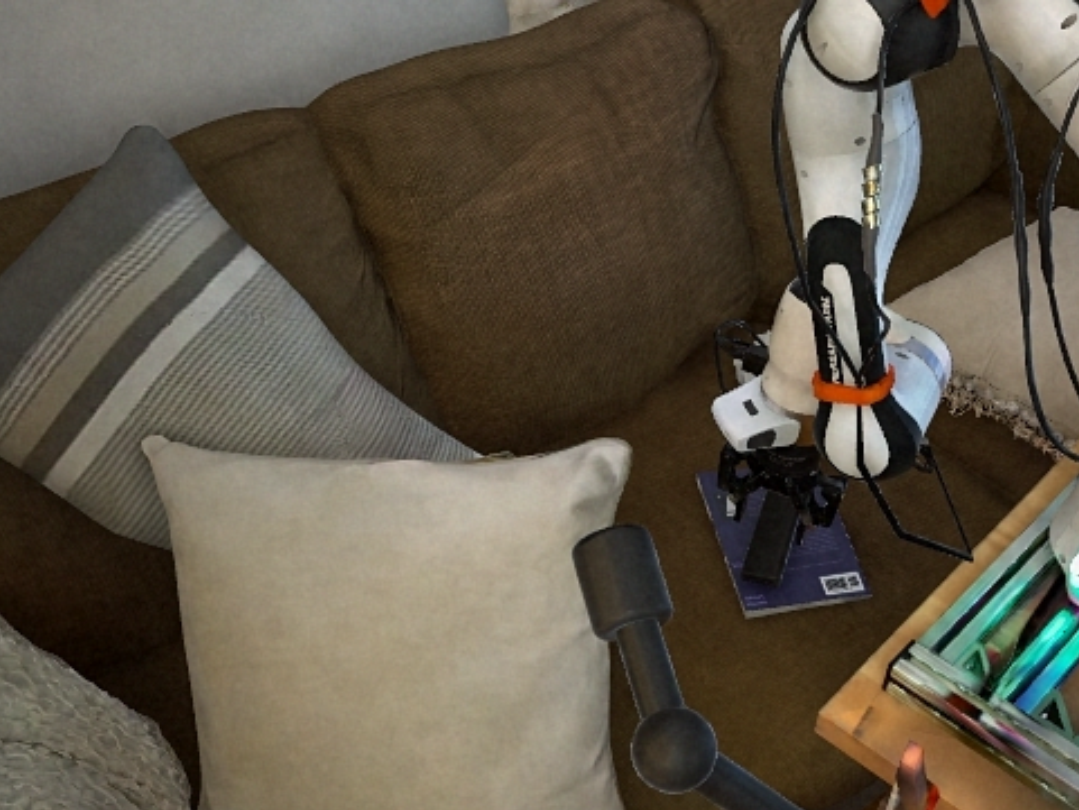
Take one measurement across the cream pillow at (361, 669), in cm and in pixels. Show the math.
Physical size ≈ 38.4 cm
Edges: (190, 677), (609, 658)
Size in pixels = √((609 - 190)² + (677 - 658)²) = 419 px
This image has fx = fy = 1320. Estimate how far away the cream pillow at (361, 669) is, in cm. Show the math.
Distance from the camera = focal length × physical size / size in pixels = 1320 × 38.4 / 419 = 121.0 cm
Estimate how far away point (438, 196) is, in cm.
152.8
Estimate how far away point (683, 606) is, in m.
1.539
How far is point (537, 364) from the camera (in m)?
1.637
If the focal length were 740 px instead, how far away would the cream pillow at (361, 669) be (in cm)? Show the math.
Distance from the camera = focal length × physical size / size in pixels = 740 × 38.4 / 419 = 67.8 cm
